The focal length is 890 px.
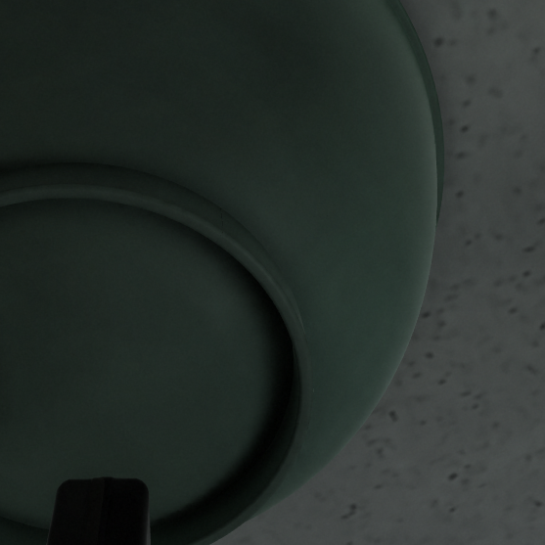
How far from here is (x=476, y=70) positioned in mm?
218

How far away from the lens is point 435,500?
27.9 centimetres

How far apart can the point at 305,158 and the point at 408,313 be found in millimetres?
46

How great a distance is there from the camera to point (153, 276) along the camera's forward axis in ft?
0.465

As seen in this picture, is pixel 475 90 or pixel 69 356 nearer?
pixel 69 356

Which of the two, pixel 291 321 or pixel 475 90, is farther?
pixel 475 90

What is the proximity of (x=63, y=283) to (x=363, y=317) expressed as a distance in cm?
5.5

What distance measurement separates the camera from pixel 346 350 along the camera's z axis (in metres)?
0.162

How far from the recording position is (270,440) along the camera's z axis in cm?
16.3

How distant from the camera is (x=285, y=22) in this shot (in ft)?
0.512

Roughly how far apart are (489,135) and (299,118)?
91 millimetres

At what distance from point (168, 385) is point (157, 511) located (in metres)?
0.030

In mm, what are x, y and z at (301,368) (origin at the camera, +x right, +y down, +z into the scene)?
(5, 16, 146)

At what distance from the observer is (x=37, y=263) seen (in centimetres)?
13.9

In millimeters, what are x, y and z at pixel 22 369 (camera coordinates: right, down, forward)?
(-42, 16, 147)

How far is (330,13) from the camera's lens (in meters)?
0.168

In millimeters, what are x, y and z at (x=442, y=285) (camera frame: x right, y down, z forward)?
(45, 4, 244)

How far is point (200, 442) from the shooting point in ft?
0.517

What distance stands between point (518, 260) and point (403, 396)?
5.0 centimetres
